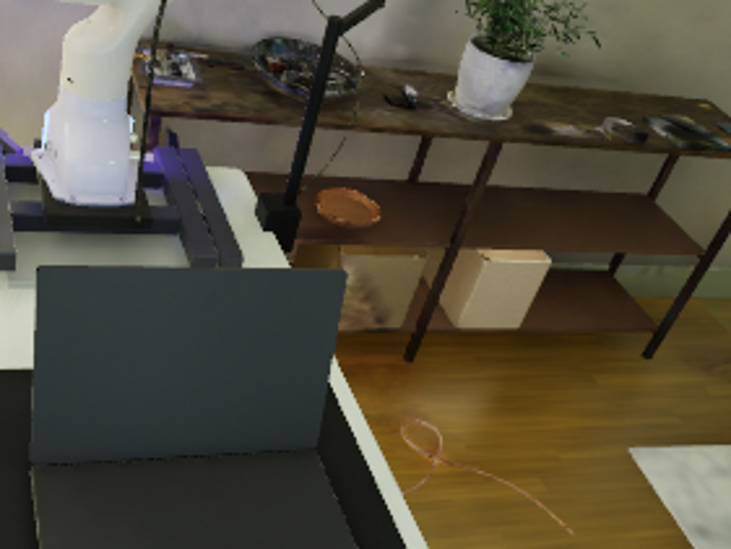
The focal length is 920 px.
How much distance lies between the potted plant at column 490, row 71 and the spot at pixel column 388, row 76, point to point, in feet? approx. 0.9 feet
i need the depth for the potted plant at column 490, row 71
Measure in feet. approx. 7.6 feet
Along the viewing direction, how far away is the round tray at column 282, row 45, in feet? approx. 7.8 feet
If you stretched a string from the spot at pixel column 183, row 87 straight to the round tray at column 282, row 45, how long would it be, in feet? approx. 1.2 feet
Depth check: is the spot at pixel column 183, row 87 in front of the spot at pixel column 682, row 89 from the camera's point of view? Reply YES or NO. YES
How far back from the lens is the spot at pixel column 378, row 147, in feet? approx. 8.8 feet
